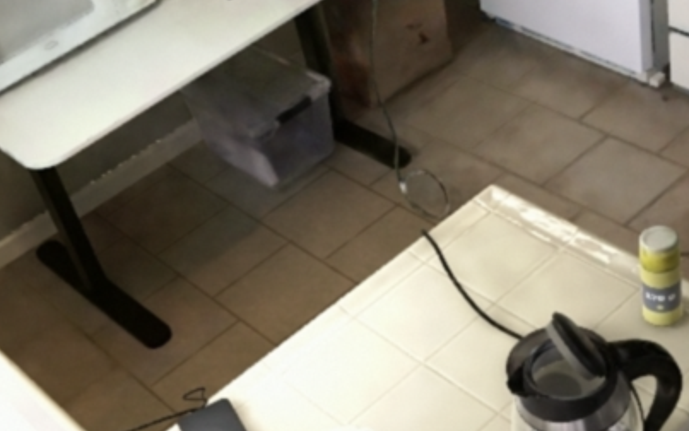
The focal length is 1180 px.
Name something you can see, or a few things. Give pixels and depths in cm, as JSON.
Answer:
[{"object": "glass electric kettle", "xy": [561, 414], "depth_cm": 133.4}, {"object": "yellow cylindrical container", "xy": [665, 308], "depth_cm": 164.2}]

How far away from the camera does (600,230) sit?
3.24 metres

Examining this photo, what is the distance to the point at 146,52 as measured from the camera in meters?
3.04

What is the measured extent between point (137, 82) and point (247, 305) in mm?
733

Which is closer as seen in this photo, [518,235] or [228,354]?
[518,235]

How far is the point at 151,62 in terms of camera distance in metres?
2.99

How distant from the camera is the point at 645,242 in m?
1.59

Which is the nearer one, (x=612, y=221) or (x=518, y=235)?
(x=518, y=235)

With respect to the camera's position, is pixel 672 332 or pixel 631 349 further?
pixel 672 332

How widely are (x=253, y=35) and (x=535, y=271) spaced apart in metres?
1.39

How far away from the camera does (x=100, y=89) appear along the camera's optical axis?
2.94 meters

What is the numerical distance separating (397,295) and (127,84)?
1.33m

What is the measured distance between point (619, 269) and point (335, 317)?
0.44 meters

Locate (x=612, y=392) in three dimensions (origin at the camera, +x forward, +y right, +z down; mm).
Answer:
(1339, 307, 202)

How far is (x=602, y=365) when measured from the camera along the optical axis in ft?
4.35

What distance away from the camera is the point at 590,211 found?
3.31 meters

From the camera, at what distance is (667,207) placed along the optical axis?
3.25 m

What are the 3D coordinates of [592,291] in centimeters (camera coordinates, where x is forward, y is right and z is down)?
(175.3, 37.0, 11.4)
